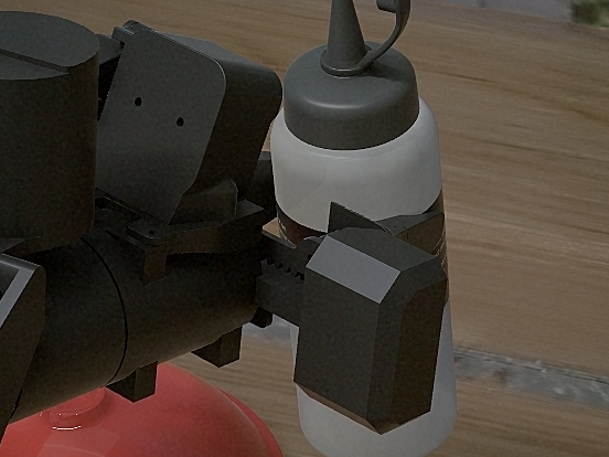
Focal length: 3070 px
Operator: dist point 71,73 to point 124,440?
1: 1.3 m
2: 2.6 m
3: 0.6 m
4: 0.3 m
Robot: 4
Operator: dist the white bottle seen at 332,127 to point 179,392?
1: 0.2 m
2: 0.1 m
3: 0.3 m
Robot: 1
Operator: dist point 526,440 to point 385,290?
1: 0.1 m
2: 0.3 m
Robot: 2
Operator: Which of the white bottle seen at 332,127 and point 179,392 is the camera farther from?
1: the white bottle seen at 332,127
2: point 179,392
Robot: 2
